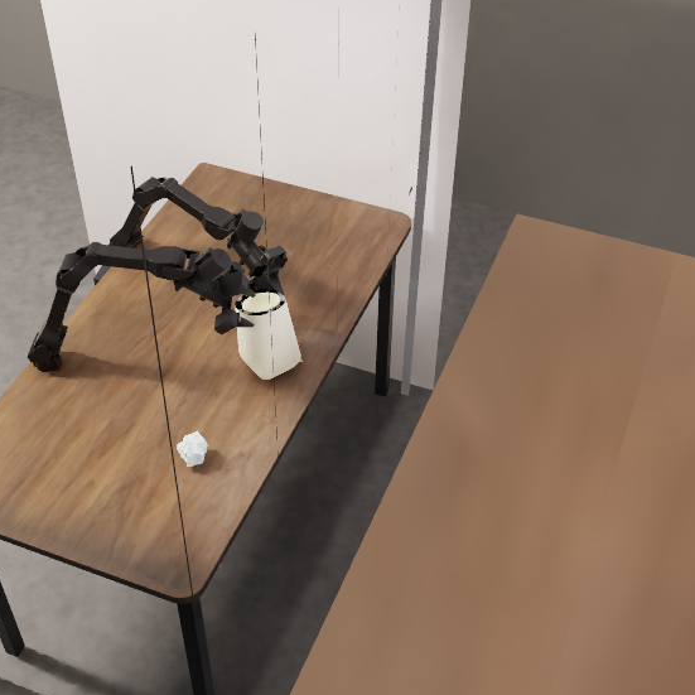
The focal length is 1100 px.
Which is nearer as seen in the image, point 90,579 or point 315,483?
point 90,579

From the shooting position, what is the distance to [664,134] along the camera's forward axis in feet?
13.31

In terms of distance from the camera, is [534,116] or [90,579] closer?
[90,579]

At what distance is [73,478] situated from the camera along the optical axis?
2611 millimetres

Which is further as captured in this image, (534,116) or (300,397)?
(534,116)

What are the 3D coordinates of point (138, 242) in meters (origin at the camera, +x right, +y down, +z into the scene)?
(-0.607, -0.303, 3.196)

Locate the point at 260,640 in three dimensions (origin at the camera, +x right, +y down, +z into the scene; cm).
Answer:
(-24.9, 83.6, 313.8)

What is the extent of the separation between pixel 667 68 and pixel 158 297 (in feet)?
6.67

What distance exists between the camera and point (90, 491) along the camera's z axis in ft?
8.48

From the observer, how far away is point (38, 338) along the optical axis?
276.4 cm

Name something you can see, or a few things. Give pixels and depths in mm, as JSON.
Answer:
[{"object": "crumpled paper", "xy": [196, 453], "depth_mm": 2601}]

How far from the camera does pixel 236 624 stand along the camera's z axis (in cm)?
317.2

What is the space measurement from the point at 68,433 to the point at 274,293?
2.018ft

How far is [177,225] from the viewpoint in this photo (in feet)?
10.80

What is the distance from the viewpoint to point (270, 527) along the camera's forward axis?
3.42m

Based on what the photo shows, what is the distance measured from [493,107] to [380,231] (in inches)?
48.38

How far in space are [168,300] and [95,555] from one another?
846 millimetres

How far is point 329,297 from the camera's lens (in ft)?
10.09
